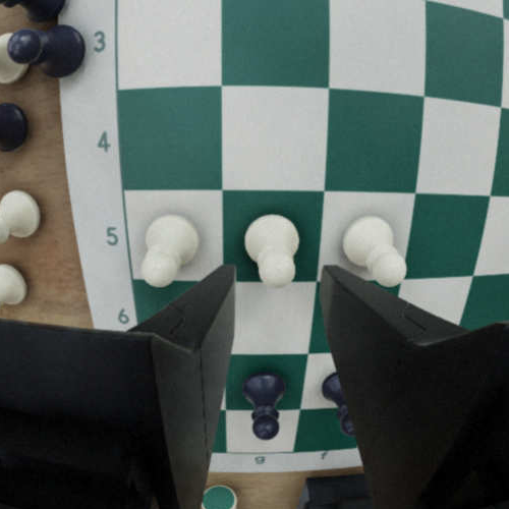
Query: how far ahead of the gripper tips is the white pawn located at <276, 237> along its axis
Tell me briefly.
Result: Roughly 25 mm.
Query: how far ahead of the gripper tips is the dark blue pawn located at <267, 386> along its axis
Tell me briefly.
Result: Roughly 29 mm.
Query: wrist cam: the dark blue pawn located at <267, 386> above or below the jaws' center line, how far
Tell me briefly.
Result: I'd say 70 mm down.
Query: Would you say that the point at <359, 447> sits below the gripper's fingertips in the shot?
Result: Yes.
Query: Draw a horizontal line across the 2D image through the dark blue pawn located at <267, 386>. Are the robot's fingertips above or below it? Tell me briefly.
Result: The robot's fingertips appear above the dark blue pawn located at <267, 386> in the 2D image.
